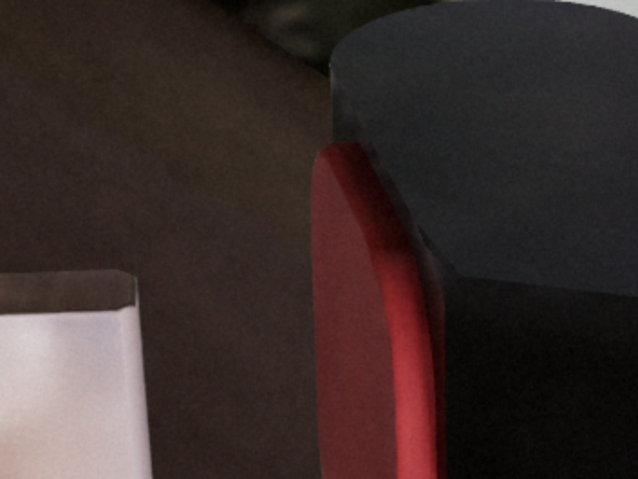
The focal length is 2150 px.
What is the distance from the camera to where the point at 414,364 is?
0.426 feet

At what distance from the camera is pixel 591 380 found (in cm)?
12.4

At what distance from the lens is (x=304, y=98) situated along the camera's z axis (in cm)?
42.2

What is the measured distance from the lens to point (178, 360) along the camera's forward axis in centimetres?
30.5

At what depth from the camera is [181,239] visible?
0.337 m

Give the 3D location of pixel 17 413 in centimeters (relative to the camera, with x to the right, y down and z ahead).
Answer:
(-2.4, 1.4, 17.3)

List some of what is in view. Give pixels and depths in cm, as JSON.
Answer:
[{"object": "broad pale stick", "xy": [13, 427], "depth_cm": 17.4}]

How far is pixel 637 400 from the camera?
124mm

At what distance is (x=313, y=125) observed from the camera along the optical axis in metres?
0.414

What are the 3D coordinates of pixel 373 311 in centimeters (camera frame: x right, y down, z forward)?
(0.3, 0.5, 13.4)

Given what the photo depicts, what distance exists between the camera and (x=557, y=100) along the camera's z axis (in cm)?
14.8
